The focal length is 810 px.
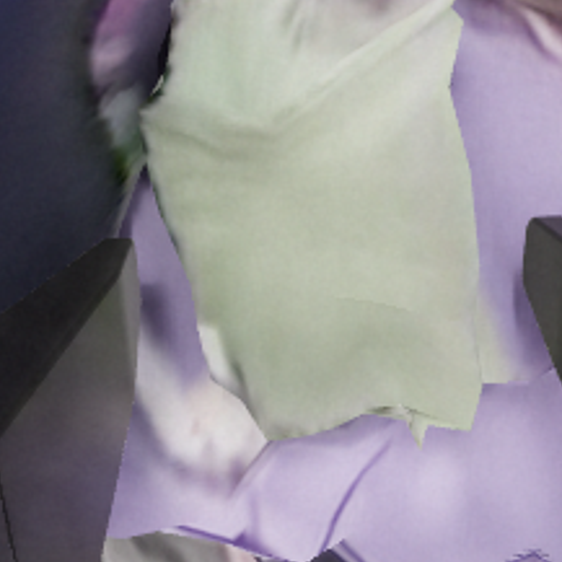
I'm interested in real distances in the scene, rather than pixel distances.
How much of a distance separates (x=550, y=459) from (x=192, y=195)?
69mm

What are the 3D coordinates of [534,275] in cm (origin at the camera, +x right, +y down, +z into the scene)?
(3.3, -0.1, 11.0)

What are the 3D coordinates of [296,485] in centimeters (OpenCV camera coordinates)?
(0.2, 3.0, 12.7)

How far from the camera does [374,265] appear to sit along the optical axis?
111mm

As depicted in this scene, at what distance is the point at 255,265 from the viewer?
4.26 inches

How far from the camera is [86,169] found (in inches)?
4.36

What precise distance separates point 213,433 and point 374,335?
29 mm

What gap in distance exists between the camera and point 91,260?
9.8 cm

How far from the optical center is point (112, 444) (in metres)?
0.094

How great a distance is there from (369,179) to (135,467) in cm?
5.3

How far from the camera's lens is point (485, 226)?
12.6 centimetres

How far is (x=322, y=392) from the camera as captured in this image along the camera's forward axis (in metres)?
0.110

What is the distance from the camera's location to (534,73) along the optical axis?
128 mm
